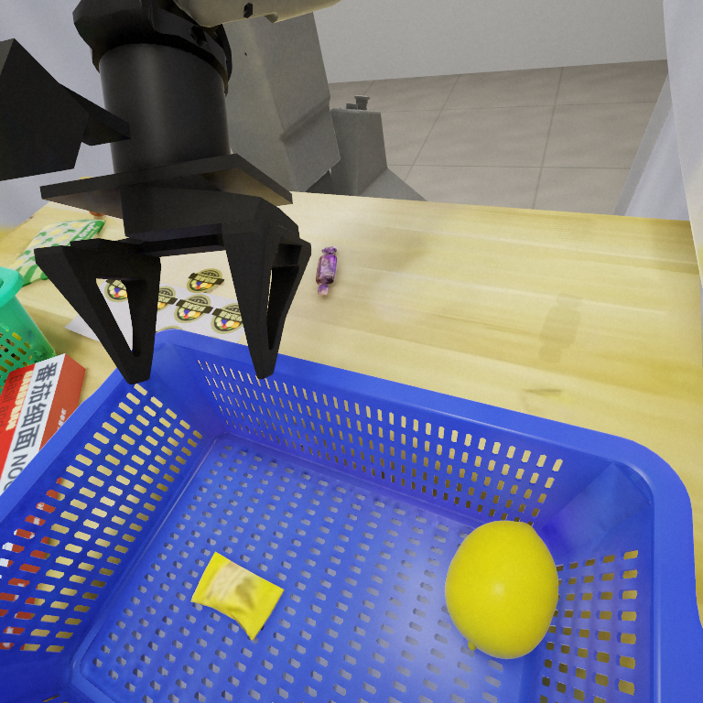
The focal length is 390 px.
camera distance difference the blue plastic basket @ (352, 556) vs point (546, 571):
66 millimeters
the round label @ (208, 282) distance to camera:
499 millimeters
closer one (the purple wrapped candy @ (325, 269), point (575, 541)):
point (575, 541)
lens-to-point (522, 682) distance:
219 millimeters
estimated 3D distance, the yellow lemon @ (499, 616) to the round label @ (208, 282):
457 millimeters
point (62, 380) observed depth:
406 millimeters
